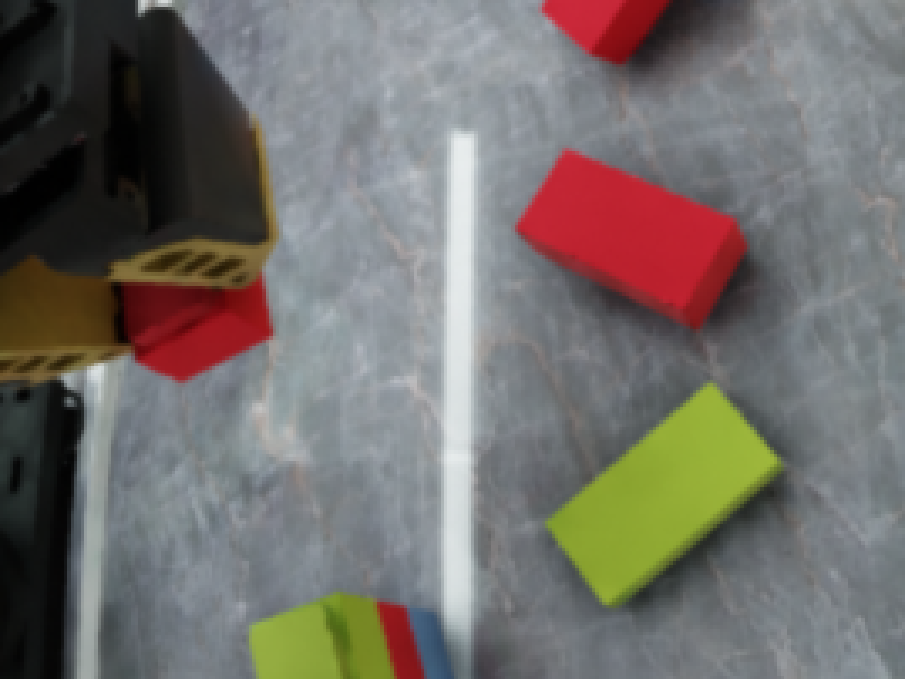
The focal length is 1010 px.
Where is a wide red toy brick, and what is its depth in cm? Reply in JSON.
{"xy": [691, 247], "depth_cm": 29.0}
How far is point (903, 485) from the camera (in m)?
0.273
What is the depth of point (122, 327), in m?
0.237
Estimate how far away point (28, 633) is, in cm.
34.8
